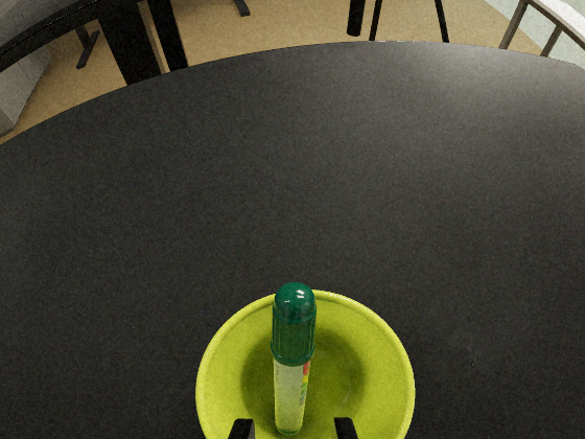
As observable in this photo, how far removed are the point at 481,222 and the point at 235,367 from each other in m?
0.234

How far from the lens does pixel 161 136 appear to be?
286mm

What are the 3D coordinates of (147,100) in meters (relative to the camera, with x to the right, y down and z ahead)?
(-0.174, -0.144, 0.315)

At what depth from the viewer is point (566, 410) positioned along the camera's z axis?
5.84 inches

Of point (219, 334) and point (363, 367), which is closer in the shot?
point (219, 334)

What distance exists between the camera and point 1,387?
161mm

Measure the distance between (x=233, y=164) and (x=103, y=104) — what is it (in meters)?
0.226

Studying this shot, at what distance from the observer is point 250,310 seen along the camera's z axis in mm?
113

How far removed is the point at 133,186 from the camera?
0.845ft

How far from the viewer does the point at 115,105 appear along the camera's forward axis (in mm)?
317

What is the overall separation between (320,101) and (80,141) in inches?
11.20

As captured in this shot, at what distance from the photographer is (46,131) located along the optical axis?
0.308m

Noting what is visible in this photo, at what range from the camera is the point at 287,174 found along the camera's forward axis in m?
0.259

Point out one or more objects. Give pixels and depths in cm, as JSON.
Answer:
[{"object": "green marker", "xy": [294, 410], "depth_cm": 13.1}]

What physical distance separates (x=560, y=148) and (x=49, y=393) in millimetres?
633

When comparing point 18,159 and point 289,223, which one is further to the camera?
point 18,159

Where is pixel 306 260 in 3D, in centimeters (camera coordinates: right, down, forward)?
(1.1, 3.1, 22.3)

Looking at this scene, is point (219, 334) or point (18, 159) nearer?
point (219, 334)
